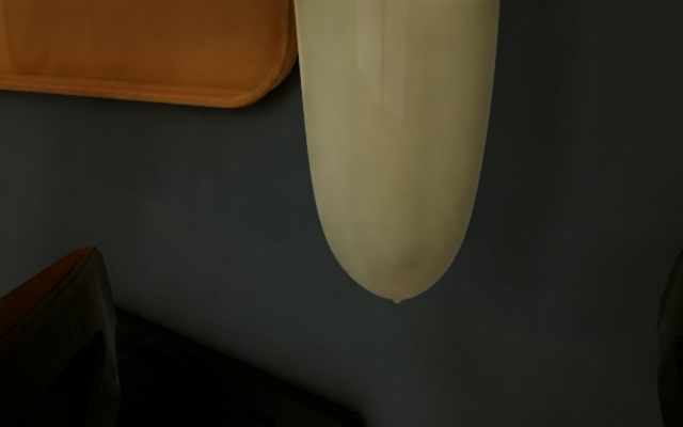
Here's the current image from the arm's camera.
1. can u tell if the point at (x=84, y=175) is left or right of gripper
left
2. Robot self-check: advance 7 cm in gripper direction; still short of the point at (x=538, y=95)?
yep
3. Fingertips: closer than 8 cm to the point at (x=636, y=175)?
nope
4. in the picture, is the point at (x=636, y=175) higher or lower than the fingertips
higher
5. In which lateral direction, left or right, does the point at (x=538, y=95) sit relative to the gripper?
right
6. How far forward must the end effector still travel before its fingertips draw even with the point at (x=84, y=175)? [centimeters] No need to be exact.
24 cm
